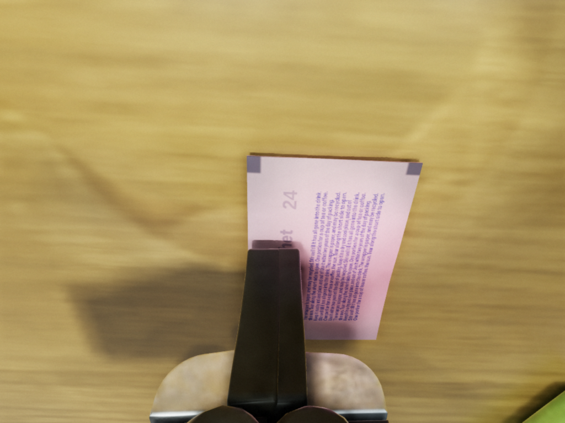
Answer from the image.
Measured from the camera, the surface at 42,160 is 0.082 m away.
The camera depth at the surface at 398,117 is 0.076 m.
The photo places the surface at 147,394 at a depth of 0.124 m.
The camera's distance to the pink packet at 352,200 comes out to 0.082 m.
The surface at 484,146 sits 0.079 m from the camera.
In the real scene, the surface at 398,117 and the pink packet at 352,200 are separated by 0.019 m, point to point.
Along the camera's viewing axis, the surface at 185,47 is 0.070 m out.
